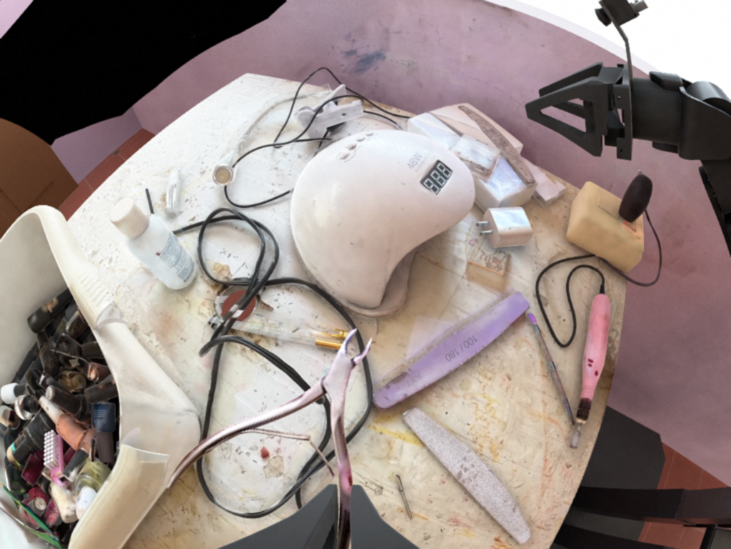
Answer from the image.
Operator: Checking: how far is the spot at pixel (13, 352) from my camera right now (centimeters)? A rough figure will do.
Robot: approx. 22 cm
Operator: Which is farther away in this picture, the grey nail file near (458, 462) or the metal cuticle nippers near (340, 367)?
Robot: the grey nail file
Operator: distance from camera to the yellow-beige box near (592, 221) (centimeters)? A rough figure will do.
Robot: approx. 29 cm
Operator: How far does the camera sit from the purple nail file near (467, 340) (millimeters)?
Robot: approx. 262 mm
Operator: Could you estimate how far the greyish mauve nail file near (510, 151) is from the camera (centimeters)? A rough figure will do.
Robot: approx. 36 cm
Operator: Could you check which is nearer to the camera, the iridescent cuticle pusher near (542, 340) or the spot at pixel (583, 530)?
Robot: the iridescent cuticle pusher near (542, 340)
